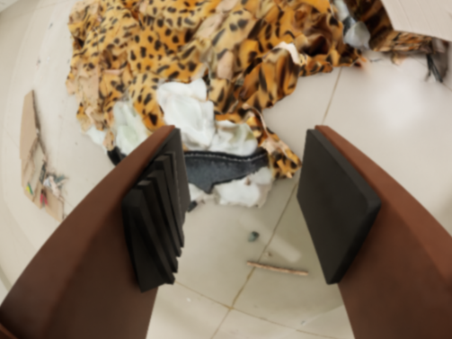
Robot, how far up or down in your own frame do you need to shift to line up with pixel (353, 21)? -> Up by 11.9 centimetres.
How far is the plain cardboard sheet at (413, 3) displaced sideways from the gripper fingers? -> Right by 26.6 centimetres.
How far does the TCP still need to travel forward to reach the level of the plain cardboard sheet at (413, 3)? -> Approx. 20.6 centimetres.
